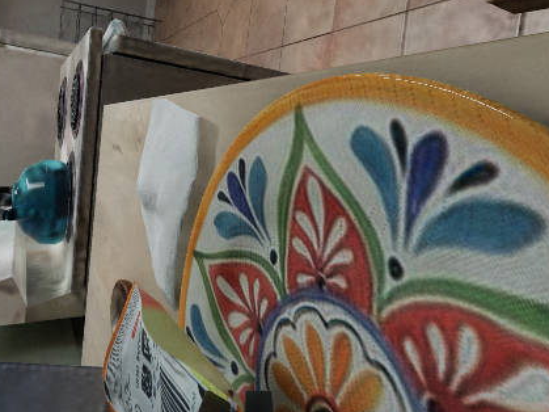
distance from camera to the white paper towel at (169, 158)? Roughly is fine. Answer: 32 cm
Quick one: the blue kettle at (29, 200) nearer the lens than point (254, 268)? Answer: No
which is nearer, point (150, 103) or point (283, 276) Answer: Point (283, 276)
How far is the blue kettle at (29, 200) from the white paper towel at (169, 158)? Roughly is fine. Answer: 69 cm
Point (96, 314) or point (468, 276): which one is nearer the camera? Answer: Point (468, 276)
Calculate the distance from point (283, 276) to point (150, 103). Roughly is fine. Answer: 30 cm
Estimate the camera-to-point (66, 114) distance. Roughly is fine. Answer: 116 cm
